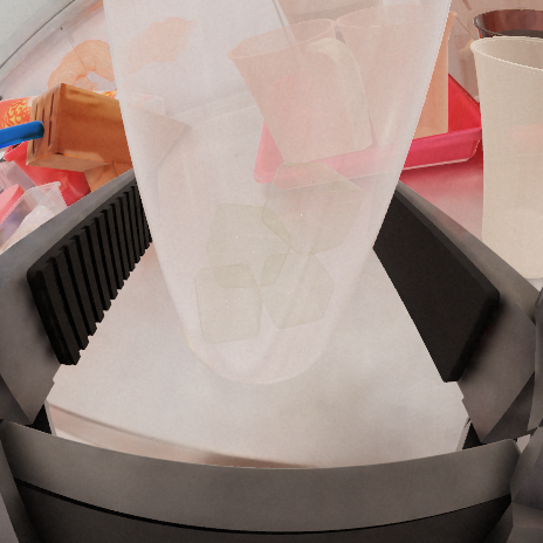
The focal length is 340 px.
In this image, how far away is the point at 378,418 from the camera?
0.160 meters

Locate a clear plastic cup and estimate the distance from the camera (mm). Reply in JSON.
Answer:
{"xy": [260, 172], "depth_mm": 51}

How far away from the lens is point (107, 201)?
68mm

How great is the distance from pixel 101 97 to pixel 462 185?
42.0 centimetres

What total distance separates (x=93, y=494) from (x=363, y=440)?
165 mm

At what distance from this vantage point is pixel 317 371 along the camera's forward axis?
7.47 inches

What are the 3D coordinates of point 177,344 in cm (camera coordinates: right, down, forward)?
(-6.9, 5.4, 23.8)

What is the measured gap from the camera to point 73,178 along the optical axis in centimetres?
45.6

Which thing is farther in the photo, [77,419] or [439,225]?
[77,419]

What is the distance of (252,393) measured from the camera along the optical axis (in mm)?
194

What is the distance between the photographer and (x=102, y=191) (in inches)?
2.82

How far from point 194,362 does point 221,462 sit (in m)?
0.076

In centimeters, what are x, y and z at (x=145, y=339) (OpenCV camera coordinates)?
(-9.9, 5.5, 25.1)

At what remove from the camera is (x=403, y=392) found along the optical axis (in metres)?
0.164

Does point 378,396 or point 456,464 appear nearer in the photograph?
point 456,464

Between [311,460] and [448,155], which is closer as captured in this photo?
[311,460]

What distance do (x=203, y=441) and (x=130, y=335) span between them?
120 millimetres

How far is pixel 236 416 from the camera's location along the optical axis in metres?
0.187
